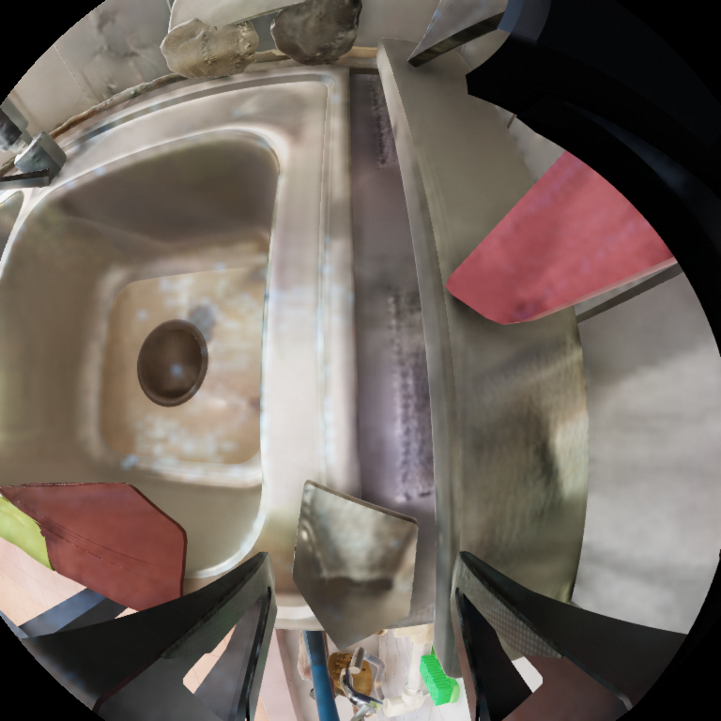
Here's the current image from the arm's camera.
**Shift the hand to face the maroon cloth at pixel (140, 563): how much over and up or down?**
Left by 118 millimeters / down by 43 millimeters

**Sideways adjustment for the grey flat slab at pixel (375, 559)?**
Right by 6 millimeters

**depth from camera for the grey flat slab at pixel (375, 559)**
Around 106 millimeters

**Looking at this wrist-camera photo, should the end effector go up or down to be pointed right at pixel (347, 278)?**
Up

**What about pixel (99, 415), within 300 millimeters of the jaw tips?**
No

